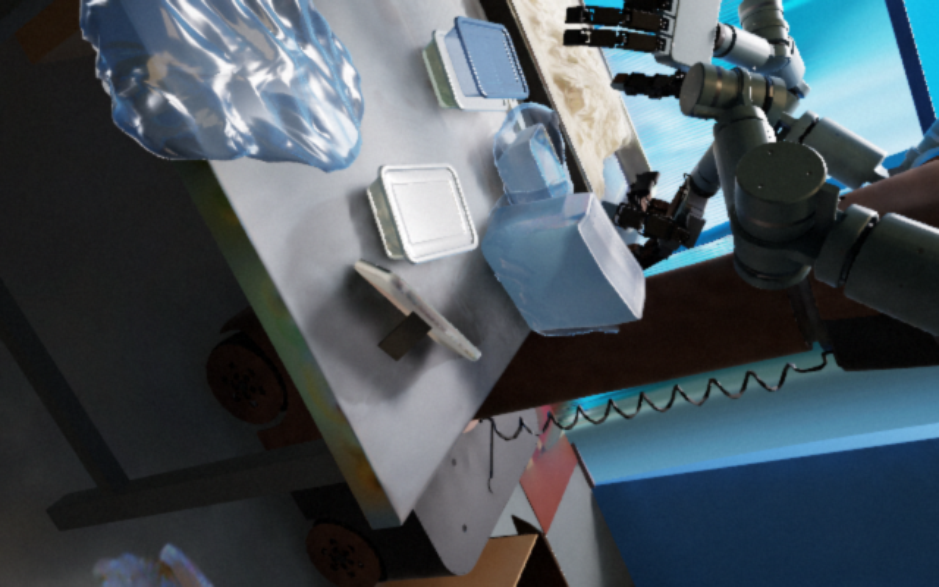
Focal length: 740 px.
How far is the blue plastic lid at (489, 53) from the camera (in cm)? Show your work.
Physical size ≈ 10.5 cm
Edges: (477, 19), (505, 98)
Size in pixels = √((505 − 477)² + (98 − 19)²) = 84 px
Distance from the camera = focal length × physical size ÷ size in pixels = 740 × 10.5 ÷ 84 = 92.5 cm
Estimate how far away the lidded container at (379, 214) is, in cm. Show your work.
Physical size ≈ 7.8 cm
Edges: (371, 184), (396, 259)
Size in pixels = √((396 − 371)² + (259 − 184)²) = 79 px
Distance from the camera = focal length × physical size ÷ size in pixels = 740 × 7.8 ÷ 79 = 73.1 cm
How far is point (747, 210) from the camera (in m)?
0.660
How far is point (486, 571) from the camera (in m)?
1.253
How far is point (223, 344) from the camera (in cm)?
115.4
